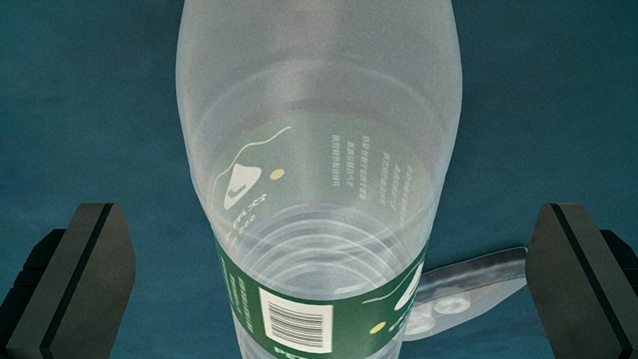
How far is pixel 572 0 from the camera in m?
0.152

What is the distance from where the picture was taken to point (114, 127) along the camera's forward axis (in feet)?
0.621

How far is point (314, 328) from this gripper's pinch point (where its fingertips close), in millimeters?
43

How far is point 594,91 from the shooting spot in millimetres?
178

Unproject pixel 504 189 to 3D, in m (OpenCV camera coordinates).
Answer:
(0.069, 0.004, 0.216)

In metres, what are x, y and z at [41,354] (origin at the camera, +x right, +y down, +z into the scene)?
(-0.042, 0.026, 0.088)

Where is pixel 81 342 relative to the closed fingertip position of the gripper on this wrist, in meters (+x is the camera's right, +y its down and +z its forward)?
(-0.043, 0.020, -0.029)

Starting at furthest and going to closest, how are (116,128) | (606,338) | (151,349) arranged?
(151,349) → (116,128) → (606,338)

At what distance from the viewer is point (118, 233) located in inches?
4.61

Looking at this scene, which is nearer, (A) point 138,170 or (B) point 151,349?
(A) point 138,170

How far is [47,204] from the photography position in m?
0.223

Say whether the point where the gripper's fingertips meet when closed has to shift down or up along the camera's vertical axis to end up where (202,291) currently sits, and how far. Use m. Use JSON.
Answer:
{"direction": "down", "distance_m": 0.046}

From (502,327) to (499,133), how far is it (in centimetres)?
15.8

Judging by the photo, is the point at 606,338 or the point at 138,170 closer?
the point at 606,338

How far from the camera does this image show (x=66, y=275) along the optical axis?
9.9cm

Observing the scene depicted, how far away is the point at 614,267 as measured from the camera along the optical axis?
10.0 centimetres

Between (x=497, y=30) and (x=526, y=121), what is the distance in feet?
0.133

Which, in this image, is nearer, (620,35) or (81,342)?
(81,342)

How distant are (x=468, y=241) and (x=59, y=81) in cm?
16.7

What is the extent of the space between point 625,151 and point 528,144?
35 millimetres

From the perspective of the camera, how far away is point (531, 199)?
222 mm

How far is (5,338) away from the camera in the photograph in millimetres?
93

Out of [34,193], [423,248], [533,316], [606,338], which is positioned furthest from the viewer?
[533,316]

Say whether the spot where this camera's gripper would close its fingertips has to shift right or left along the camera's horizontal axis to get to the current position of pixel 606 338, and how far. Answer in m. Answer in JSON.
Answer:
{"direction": "right", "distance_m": 0.043}

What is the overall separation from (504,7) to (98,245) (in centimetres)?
11.6

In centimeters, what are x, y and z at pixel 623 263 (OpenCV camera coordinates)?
(5.6, 1.5, 10.6)

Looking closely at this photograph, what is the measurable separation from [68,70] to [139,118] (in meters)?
0.026
